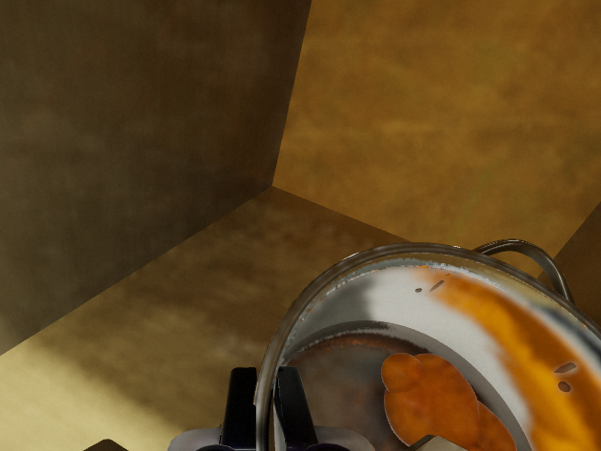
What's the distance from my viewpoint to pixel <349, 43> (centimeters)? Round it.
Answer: 35cm.
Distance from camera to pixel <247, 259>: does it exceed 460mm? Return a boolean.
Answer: False
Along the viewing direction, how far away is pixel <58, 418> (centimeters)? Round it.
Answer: 14cm.
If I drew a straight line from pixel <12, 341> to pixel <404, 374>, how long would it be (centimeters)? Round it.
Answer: 18cm.
